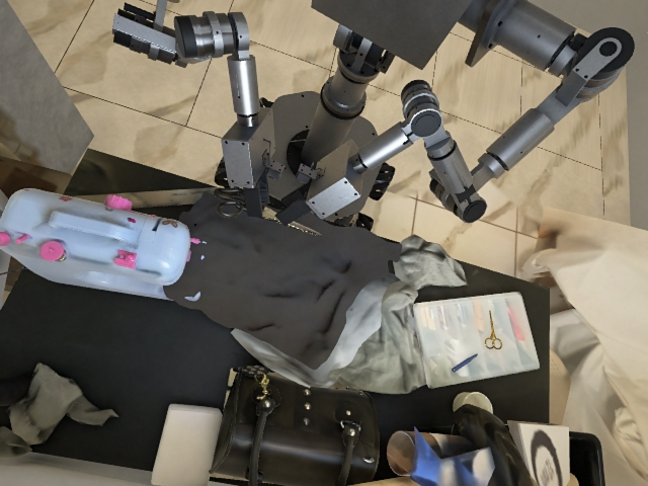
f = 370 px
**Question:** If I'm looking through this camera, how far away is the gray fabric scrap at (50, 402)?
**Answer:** Approx. 0.650 meters

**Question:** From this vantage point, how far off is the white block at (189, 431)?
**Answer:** Approx. 0.673 meters

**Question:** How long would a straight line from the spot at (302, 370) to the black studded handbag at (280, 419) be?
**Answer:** Approx. 0.160 meters

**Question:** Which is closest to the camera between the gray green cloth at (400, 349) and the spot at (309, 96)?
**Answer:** The gray green cloth at (400, 349)

